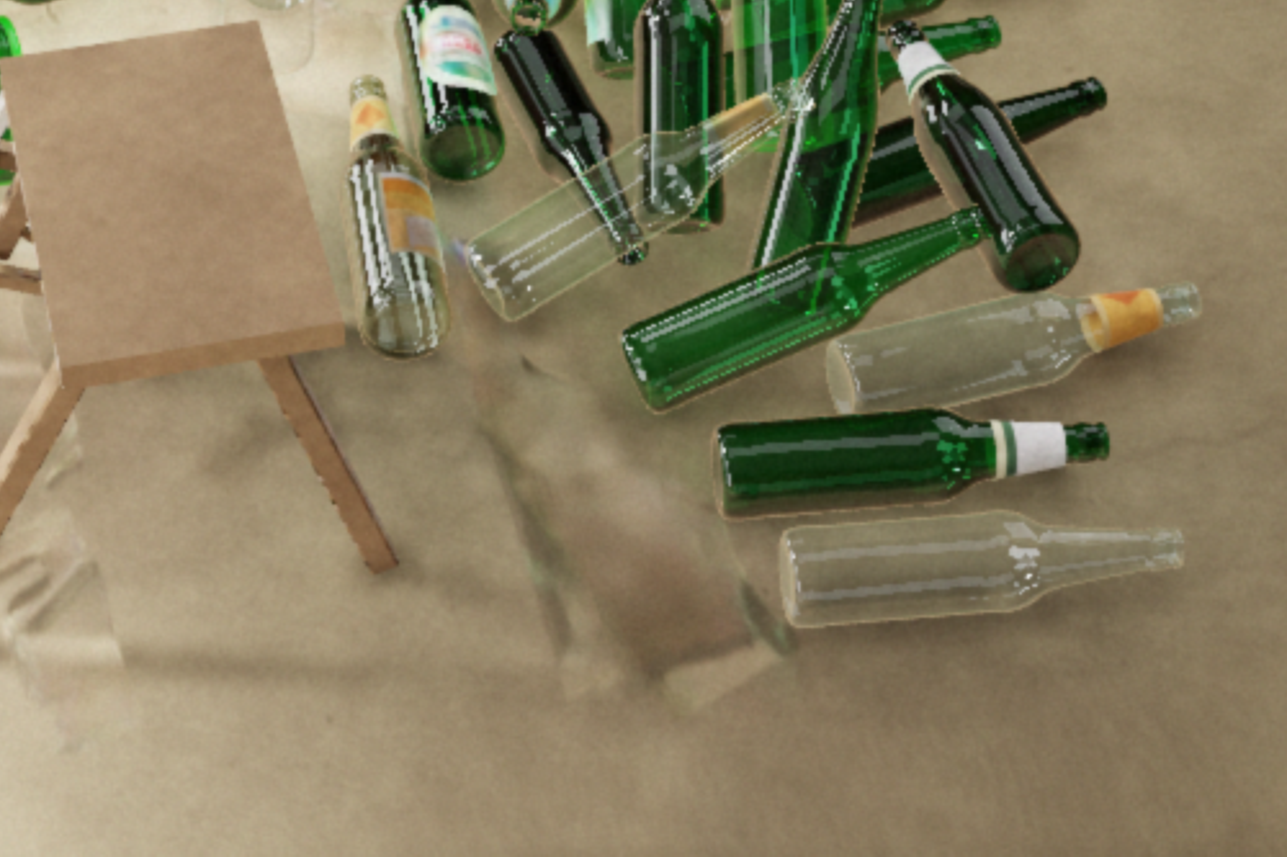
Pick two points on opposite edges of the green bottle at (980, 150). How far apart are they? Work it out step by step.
True span ≈ 6.5 cm
Endpoints: (934, 179), (1013, 130)
Span in the image = √((1013 - 934)² + (179 - 130)²) = 93 px
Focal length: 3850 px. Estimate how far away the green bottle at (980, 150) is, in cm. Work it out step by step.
Depth = focal length · true span / span in the image = 3850 · 6.5 / 93 = 269.1 cm
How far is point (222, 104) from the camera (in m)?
2.509
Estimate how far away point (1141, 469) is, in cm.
260.9
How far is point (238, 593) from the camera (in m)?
2.536
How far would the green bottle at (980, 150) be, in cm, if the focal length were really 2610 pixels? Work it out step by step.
Depth = focal length · true span / span in the image = 2610 · 6.5 / 93 = 182.4 cm
